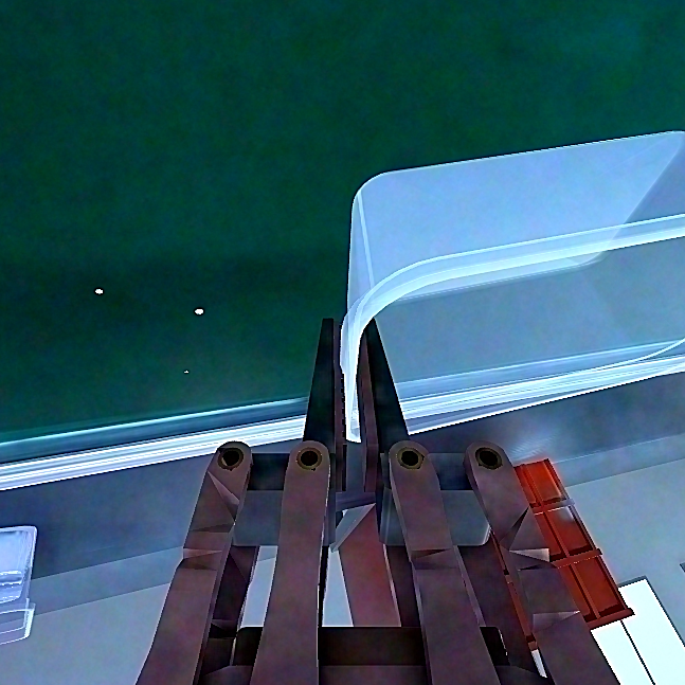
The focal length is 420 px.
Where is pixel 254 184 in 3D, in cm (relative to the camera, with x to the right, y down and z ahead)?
(-3.6, -6.4, 15.8)

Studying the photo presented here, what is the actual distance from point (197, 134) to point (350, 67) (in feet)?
0.19

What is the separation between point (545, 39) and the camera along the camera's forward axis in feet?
0.44

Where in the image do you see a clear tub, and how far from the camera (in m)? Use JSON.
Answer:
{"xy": [677, 209], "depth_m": 0.124}

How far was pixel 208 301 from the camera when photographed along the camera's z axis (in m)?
0.21

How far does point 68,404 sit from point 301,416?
0.498 feet

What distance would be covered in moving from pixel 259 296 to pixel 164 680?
16.5 cm

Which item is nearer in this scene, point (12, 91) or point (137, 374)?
point (12, 91)

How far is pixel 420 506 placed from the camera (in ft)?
0.31

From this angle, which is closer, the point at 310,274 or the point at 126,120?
the point at 126,120

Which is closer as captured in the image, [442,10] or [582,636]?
[582,636]

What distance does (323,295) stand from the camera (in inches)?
9.08

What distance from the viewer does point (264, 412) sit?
1.060 feet

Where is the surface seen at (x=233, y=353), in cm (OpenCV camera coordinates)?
(-6.7, 0.3, 25.8)

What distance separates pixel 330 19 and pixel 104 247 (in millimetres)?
124

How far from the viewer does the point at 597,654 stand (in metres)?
0.08

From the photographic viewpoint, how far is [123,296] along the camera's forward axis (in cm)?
19.4

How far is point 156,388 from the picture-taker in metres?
0.27
